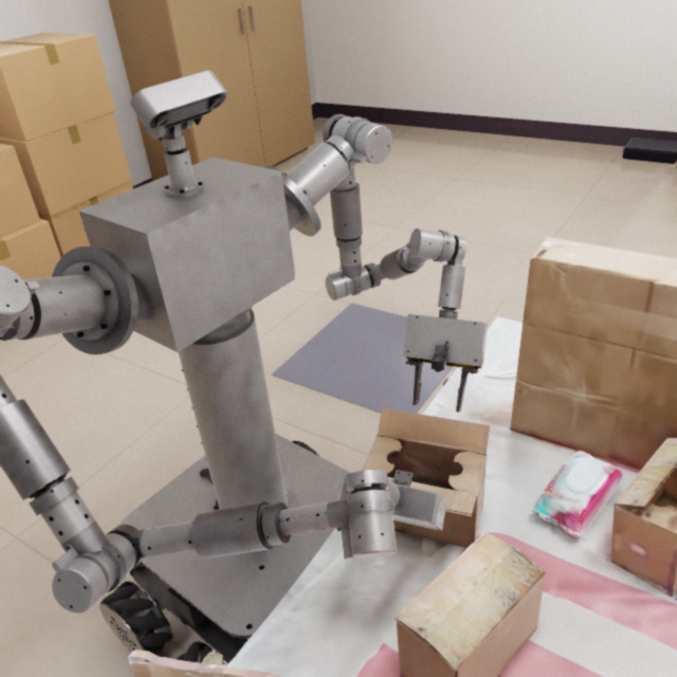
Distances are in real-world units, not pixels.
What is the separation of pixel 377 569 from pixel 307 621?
156mm

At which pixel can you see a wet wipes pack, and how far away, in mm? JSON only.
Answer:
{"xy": [565, 490], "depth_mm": 1186}

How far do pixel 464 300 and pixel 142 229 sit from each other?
2.08 meters

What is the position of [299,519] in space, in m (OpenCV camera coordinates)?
(-0.048, 0.225, 0.800)

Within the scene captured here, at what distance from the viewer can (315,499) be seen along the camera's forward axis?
1.57 metres

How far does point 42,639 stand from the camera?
1.65m

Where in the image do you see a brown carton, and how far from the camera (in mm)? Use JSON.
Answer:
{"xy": [502, 598], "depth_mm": 933}

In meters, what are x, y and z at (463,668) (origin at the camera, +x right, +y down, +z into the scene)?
(0.169, 0.445, 0.870)

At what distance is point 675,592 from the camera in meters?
1.08

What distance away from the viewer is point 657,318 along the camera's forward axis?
112.6cm

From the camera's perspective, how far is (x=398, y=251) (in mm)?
1353

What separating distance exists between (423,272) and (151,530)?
7.879ft

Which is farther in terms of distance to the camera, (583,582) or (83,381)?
(83,381)

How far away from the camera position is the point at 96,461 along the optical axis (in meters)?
2.18

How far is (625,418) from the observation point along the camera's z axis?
4.144 ft

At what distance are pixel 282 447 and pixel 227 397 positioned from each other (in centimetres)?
53.2

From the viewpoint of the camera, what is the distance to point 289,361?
2575 millimetres

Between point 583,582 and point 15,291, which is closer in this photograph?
point 15,291

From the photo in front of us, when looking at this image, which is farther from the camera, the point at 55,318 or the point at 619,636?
the point at 619,636
